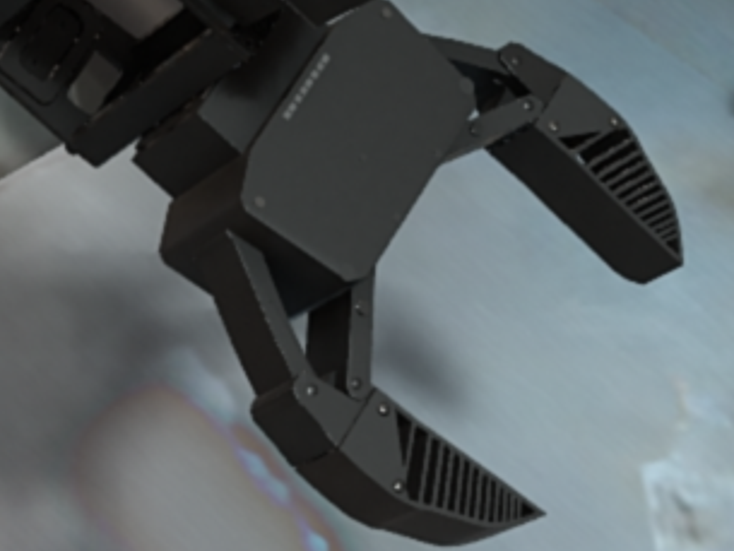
Question: Give the depth of pixel <172, 275> relative to the camera.
[A] 525 mm
[B] 1143 mm
Answer: [B]

Question: Give the depth of pixel <521, 70> relative to the camera.
[A] 917 mm
[B] 1454 mm
Answer: [A]

Question: Give the depth of pixel <703, 313> relative to the camera.
[A] 106 mm
[B] 511 mm
[C] 1123 mm
[D] 232 mm
Answer: [C]

Question: Give the depth of pixel <573, 443> relative to the camera.
[A] 1540 mm
[B] 1094 mm
Answer: [B]

Question: Give the depth of pixel <90, 244> relative to the camera.
[A] 1153 mm
[B] 1640 mm
Answer: [A]

Question: Give the depth of pixel <545, 328> relative to the camera.
[A] 541 mm
[B] 1123 mm
Answer: [B]

Question: If I'm looking through this camera, how far away is pixel <311, 123>?
[A] 140 mm
[B] 257 mm
[C] 470 mm
[D] 861 mm
Answer: [D]

